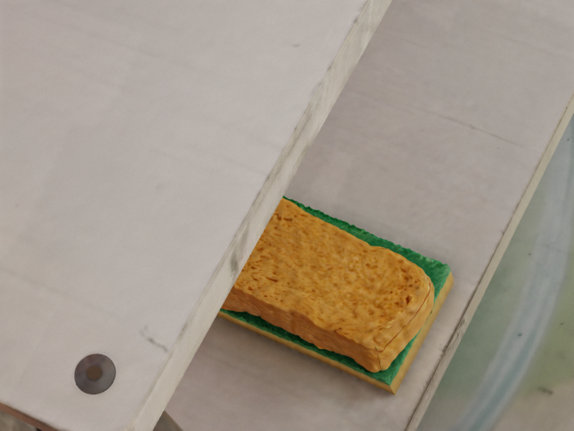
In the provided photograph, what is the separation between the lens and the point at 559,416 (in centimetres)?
80.0

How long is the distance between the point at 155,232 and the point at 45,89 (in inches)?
2.79

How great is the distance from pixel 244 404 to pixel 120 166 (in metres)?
0.284

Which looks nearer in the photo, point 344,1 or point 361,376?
point 344,1

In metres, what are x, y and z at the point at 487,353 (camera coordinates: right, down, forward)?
(0.106, 0.073, 0.823)

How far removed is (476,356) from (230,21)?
0.351 meters

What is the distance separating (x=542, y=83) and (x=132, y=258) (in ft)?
1.222

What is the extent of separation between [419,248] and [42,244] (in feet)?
1.038

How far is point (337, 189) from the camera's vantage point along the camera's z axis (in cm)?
81.0

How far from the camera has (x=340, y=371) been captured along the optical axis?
2.514ft

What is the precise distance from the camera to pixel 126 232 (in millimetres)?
499

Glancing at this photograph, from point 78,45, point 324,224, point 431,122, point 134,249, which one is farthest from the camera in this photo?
point 431,122

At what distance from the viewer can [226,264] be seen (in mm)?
490

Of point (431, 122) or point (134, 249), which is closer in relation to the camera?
point (134, 249)

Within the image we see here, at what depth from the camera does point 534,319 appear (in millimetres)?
826

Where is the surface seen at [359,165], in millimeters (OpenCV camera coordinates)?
(38, -26, 813)

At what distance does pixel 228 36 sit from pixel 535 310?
35.8 centimetres

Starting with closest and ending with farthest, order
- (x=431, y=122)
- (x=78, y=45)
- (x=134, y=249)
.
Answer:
(x=134, y=249), (x=78, y=45), (x=431, y=122)

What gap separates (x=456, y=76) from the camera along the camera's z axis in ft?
2.699

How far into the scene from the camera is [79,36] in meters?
0.536

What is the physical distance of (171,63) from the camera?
20.59 inches

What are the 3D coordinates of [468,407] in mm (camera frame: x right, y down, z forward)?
(95, 100, 813)
